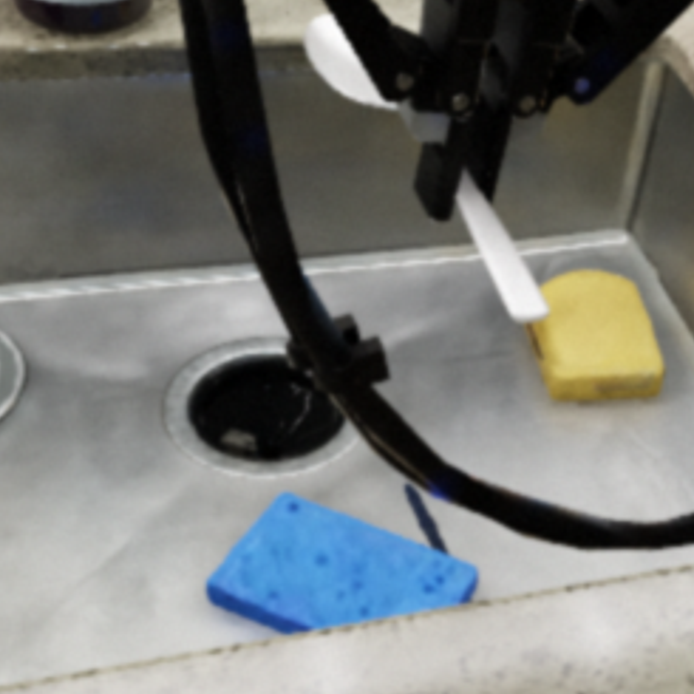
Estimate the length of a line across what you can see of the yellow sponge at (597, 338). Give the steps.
Physical size: about 7.4 cm
Edge pixels: (535, 357), (651, 322)
Size in the image = sqrt((651 - 535)^2 + (357 - 322)^2) = 121 px
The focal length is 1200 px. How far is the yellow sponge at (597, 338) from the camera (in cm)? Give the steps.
Distance from the camera = focal length * physical size / size in the image = 1200 * 7.4 / 121 = 73.4 cm
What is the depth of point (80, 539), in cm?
59.8
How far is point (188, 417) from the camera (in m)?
0.671
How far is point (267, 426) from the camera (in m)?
0.718
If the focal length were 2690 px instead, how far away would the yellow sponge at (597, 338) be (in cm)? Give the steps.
Distance from the camera = focal length * physical size / size in the image = 2690 * 7.4 / 121 = 164.5 cm
